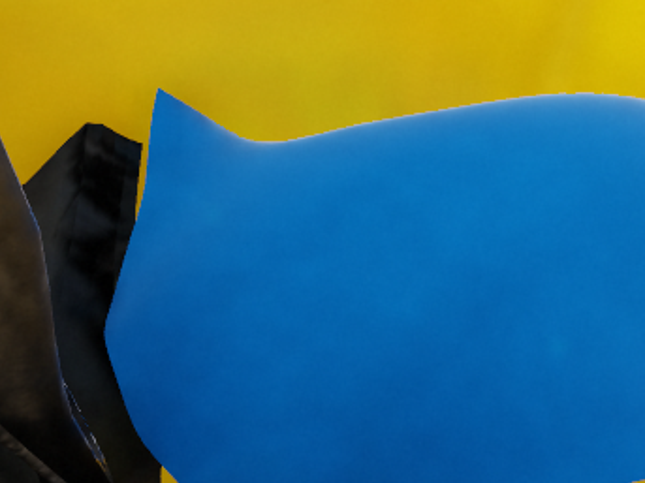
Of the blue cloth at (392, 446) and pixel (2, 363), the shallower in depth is pixel (2, 363).
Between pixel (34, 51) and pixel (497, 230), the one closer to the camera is pixel (497, 230).
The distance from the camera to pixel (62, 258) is 6 inches.
